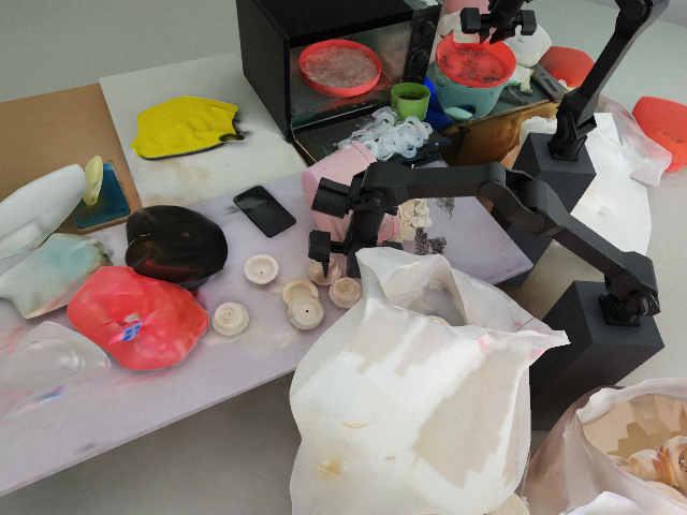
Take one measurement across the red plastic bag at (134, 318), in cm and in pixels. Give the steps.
Physical size ≈ 16.5 cm
Endpoints: (109, 351), (164, 281)
Size in the image = √((164 − 109)² + (351 − 281)²) = 89 px
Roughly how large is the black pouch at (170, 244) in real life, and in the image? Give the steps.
Physical size ≈ 21.3 cm
Endpoints: (127, 243), (227, 246)
Size in the image = √((227 − 127)² + (246 − 243)²) = 100 px
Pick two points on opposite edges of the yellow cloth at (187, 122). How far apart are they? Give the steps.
Physical size ≈ 25.3 cm
Endpoints: (138, 133), (234, 113)
Size in the image = √((234 − 138)² + (133 − 113)²) = 98 px
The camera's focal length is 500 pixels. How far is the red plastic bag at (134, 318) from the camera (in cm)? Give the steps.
Depth = focal length × physical size / size in the image = 500 × 16.5 / 89 = 92.7 cm
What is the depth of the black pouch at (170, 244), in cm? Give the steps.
Depth = focal length × physical size / size in the image = 500 × 21.3 / 100 = 106.5 cm
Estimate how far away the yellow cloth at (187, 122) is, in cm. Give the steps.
Depth = focal length × physical size / size in the image = 500 × 25.3 / 98 = 129.1 cm
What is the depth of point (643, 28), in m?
0.984
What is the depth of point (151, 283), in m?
0.984
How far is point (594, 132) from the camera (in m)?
1.680
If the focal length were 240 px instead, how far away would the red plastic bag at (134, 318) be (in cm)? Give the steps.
Depth = focal length × physical size / size in the image = 240 × 16.5 / 89 = 44.5 cm
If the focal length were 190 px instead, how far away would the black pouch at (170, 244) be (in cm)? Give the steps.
Depth = focal length × physical size / size in the image = 190 × 21.3 / 100 = 40.5 cm
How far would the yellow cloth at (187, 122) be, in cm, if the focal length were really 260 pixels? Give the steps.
Depth = focal length × physical size / size in the image = 260 × 25.3 / 98 = 67.1 cm
